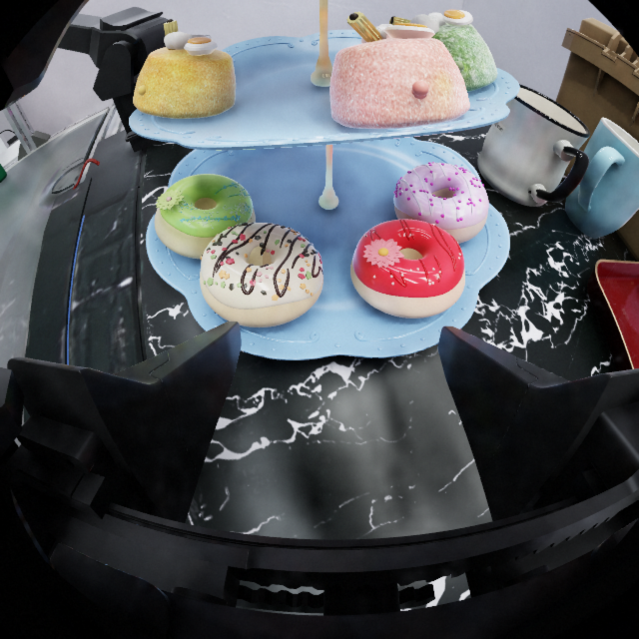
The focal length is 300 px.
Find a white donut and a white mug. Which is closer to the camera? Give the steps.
White donut: at (282, 288), depth ≈ 13.9 cm
White mug: at (537, 161), depth ≈ 18.6 cm
Compare the depths: 13.9 < 18.6
Closer to the camera: white donut
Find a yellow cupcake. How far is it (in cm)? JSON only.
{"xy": [171, 75], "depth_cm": 9.2}
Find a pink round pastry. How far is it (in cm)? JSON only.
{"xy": [389, 82], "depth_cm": 7.4}
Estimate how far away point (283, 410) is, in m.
0.15
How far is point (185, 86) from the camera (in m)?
0.10
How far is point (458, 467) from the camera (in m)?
0.14
